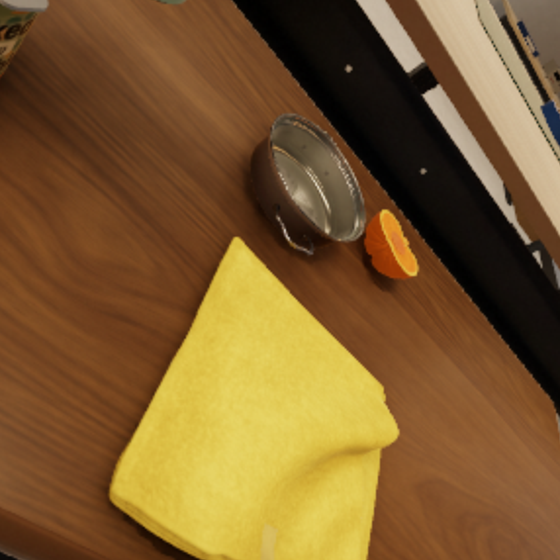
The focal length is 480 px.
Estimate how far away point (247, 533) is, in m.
0.194
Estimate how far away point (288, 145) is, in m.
0.359
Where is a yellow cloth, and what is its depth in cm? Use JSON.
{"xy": [302, 414], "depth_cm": 24.7}
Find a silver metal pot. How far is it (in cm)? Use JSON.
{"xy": [286, 157], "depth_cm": 36.0}
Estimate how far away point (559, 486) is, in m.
0.546
